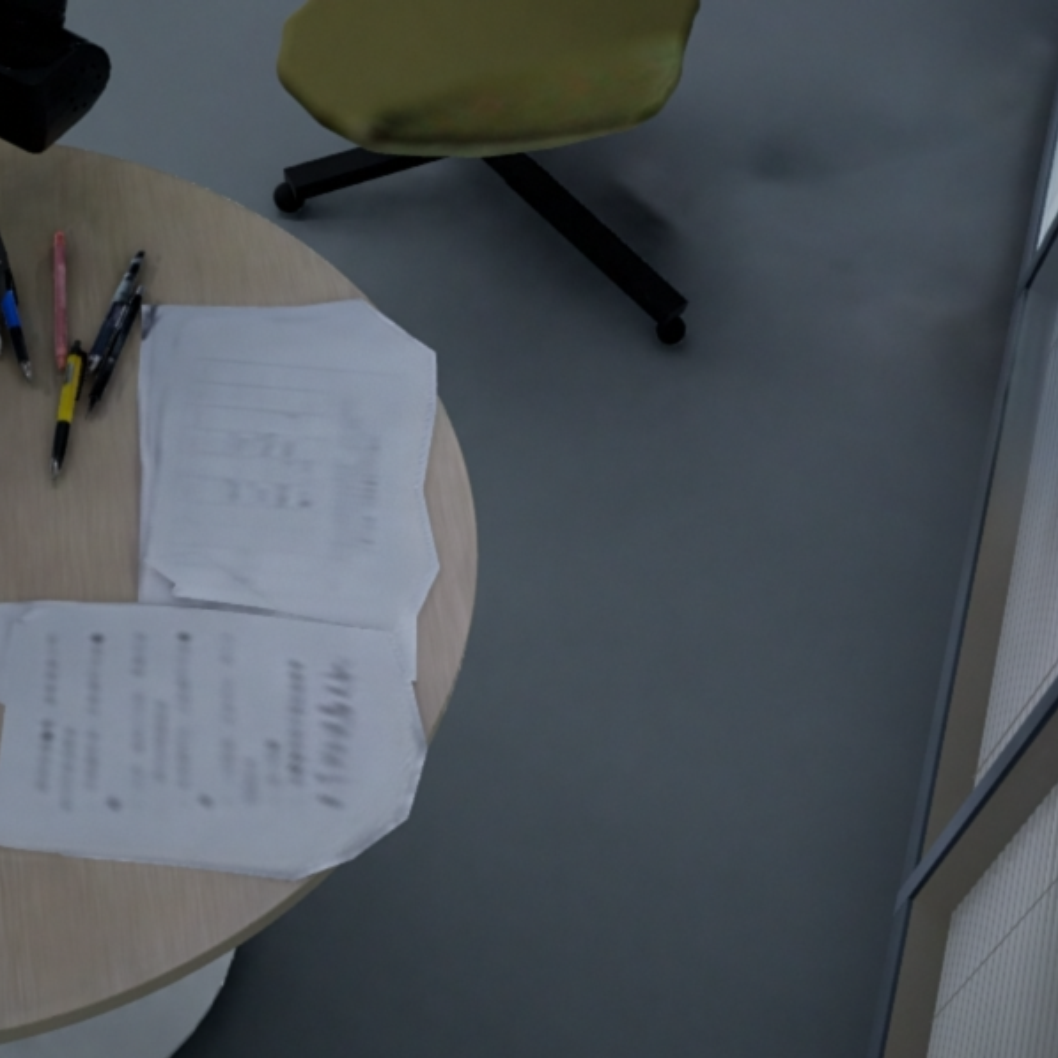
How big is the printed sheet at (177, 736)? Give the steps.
True size ~ 31.0 cm
Edges: (3, 718), (423, 763)
Size in pixels = sqrt((423 - 3)**2 + (763 - 718)**2) = 422 px
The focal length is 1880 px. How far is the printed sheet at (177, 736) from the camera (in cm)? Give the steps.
Distance = focal length * true size / size in pixels = 1880 * 31.0 / 422 = 138.1 cm
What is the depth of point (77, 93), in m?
1.611
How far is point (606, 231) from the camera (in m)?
2.758
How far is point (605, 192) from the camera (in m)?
2.920
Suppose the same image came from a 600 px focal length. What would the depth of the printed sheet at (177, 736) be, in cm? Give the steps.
Distance = focal length * true size / size in pixels = 600 * 31.0 / 422 = 44.1 cm
